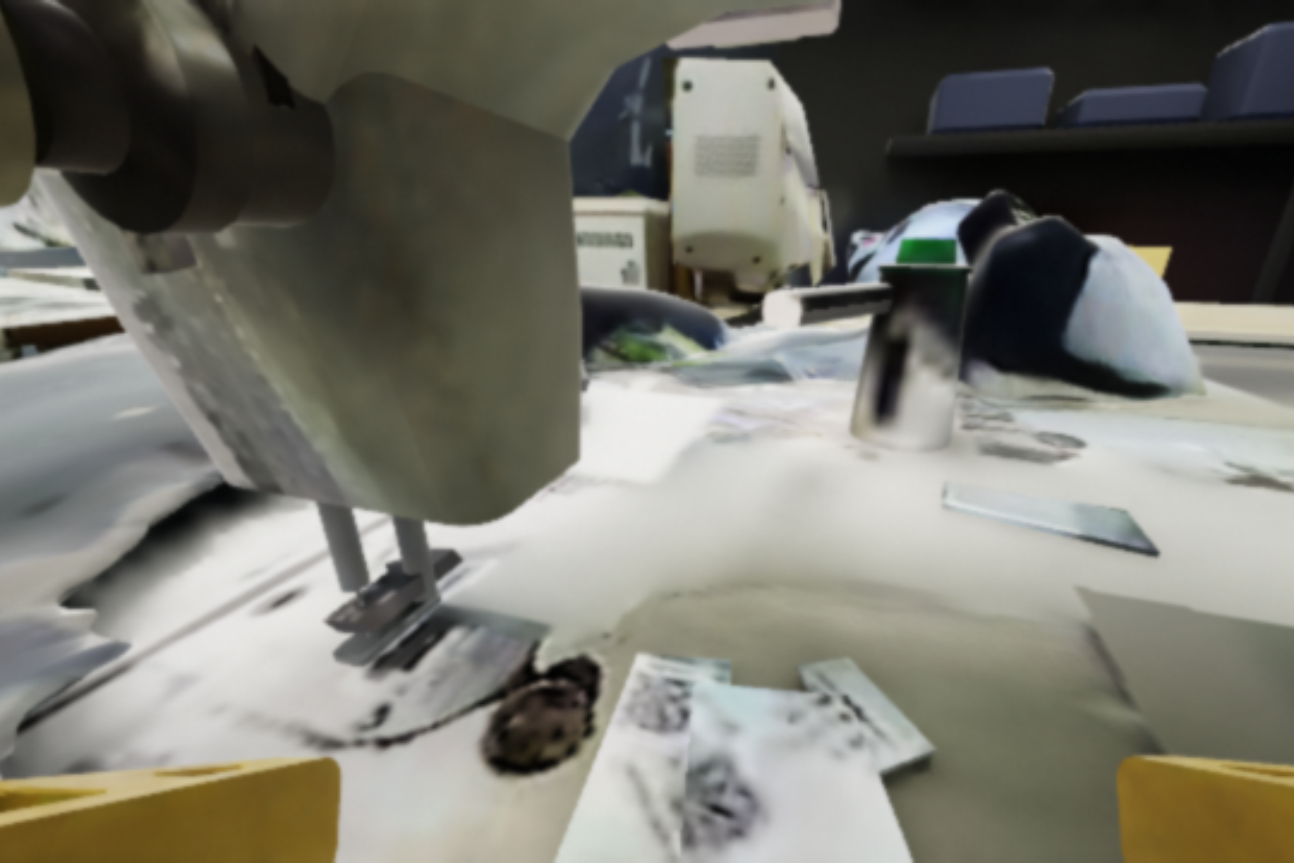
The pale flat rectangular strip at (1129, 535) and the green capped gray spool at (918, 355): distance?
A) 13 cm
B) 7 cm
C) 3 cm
A
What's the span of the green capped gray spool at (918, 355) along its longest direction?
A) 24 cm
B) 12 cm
B
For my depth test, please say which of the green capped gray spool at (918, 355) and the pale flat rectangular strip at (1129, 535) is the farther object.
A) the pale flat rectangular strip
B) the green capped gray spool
B
